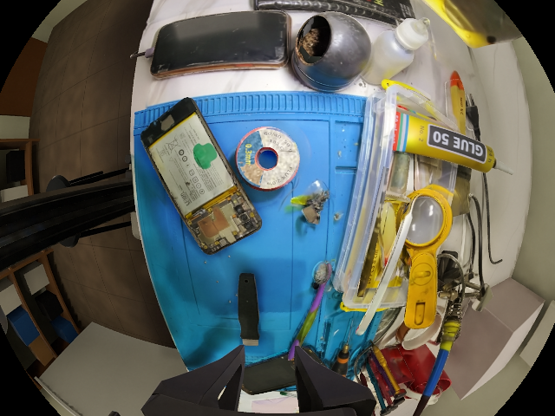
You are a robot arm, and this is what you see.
<question>Determine the distance from the yellow glue tube at pixel column 423, row 143 to point column 270, row 269.</question>
<answer>Straight line: 20.2 cm.</answer>
<question>Given the metal stand at pixel column 453, row 271 and the black phone at pixel column 264, row 44, return the one closer to the camera.</question>
<answer>The closer one is the black phone.</answer>
<question>Find the distance between point column 110, row 303 and the camera.</question>
<answer>Point column 110, row 303 sits about 107.5 cm away.</answer>
<question>Estimate depth: point column 115, row 344.</question>
<answer>I'd say 100.8 cm.</answer>
